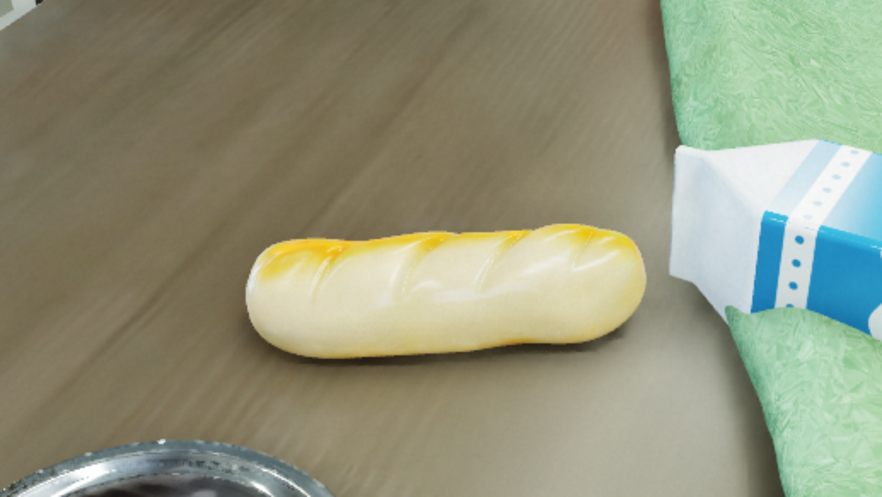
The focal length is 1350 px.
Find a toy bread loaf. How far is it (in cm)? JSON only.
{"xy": [338, 286], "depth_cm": 32.8}
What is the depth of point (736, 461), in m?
0.308
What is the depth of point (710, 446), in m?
0.312
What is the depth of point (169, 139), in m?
0.423
